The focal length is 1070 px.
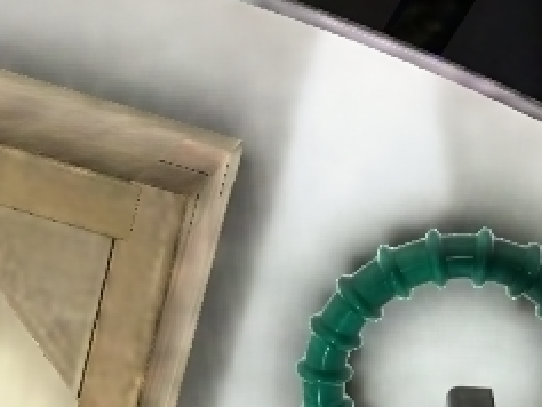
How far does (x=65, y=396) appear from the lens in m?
0.219

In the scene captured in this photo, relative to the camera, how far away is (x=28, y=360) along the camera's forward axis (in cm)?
21.8

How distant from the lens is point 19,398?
22.0 centimetres

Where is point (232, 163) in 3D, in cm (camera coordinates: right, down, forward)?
(-0.7, -0.7, 19.4)

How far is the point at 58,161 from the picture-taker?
15.5 cm

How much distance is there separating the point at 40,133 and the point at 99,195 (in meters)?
0.018

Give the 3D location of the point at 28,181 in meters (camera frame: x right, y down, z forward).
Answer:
(-0.034, -0.003, 0.156)

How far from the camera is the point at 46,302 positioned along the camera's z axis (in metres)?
0.160

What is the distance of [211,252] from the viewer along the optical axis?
0.203 m

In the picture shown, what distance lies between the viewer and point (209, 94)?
0.672ft

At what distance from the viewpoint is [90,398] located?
16.2 cm

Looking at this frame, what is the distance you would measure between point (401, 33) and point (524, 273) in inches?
6.39

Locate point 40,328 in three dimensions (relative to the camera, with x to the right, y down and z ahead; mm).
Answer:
(-34, 19, 161)

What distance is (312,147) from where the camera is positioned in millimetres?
205

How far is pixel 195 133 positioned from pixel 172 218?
0.151 feet

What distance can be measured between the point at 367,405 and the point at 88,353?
73mm

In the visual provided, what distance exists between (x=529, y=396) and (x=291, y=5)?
8.9cm
